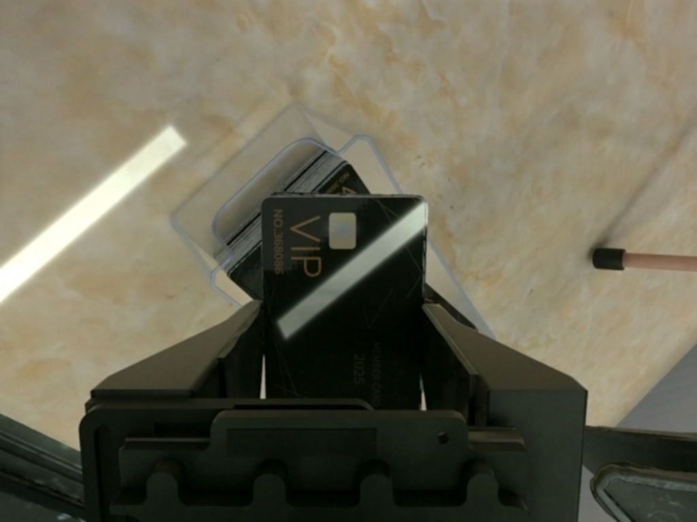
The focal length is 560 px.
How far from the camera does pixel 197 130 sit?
0.886 ft

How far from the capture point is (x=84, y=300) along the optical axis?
11.00 inches

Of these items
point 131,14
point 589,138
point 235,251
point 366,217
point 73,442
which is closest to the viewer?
point 366,217

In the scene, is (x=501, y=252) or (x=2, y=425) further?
(x=501, y=252)

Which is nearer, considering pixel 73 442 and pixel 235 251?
pixel 235 251

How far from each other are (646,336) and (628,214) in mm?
220

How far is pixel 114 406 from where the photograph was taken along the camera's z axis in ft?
0.375

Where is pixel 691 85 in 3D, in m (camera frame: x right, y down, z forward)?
(0.290, -0.148, 0.474)

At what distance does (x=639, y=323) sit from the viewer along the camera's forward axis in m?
0.637

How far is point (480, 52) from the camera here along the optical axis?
339 millimetres

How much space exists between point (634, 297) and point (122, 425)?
60.0 cm

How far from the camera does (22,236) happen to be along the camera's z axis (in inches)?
9.87

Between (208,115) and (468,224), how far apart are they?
209mm

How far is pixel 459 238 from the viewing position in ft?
1.335

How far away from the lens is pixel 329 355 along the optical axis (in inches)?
7.62

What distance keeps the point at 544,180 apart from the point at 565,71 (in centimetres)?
8.1

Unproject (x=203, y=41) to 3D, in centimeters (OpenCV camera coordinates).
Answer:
(-6.5, -9.9, 25.3)
